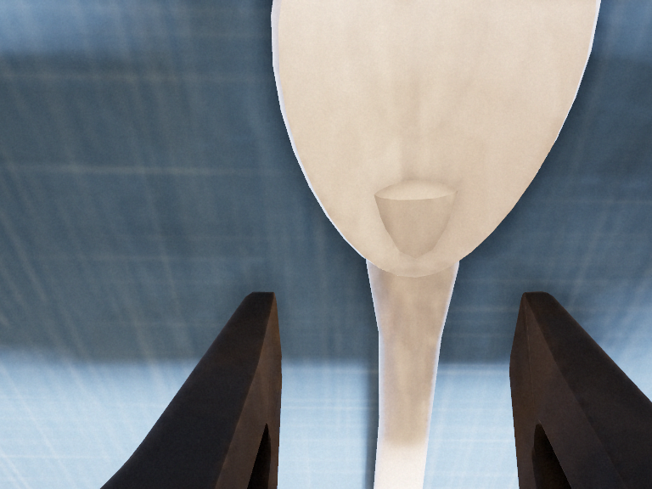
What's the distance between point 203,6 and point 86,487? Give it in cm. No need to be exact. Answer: 12 centimetres
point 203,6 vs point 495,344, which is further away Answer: point 495,344
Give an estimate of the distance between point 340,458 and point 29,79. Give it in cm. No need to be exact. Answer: 10 centimetres
